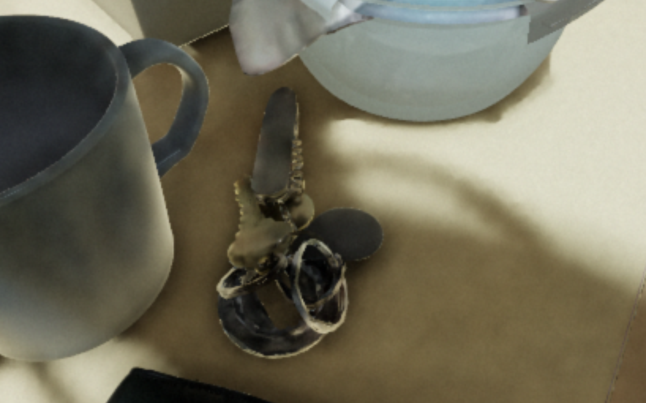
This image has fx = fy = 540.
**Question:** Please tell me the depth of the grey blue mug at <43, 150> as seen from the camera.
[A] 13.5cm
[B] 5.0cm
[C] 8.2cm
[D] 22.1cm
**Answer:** D

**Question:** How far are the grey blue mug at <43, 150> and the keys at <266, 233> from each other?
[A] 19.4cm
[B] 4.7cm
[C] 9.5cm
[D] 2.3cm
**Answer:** C

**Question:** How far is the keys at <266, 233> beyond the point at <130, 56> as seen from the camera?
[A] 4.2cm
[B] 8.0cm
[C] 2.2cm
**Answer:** A

